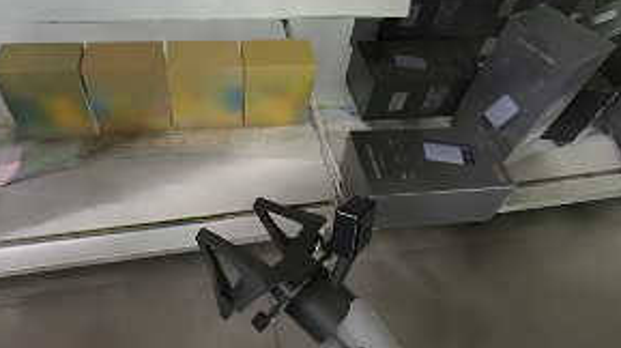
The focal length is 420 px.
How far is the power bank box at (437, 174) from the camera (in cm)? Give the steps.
True size: about 19.5 cm
Opposite edges: (342, 181), (506, 170)
Apparent size = sqrt((506 - 342)^2 + (181 - 170)^2) = 164 px
Distance = focal length * true size / apparent size = 420 * 19.5 / 164 = 49.9 cm
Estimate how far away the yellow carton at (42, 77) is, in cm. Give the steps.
True size: about 11.9 cm
Opposite edges: (41, 43), (46, 137)
Apparent size = sqrt((46 - 41)^2 + (137 - 43)^2) = 94 px
Distance = focal length * true size / apparent size = 420 * 11.9 / 94 = 53.2 cm
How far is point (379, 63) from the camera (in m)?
0.610
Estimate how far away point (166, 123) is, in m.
0.570
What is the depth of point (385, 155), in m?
0.495
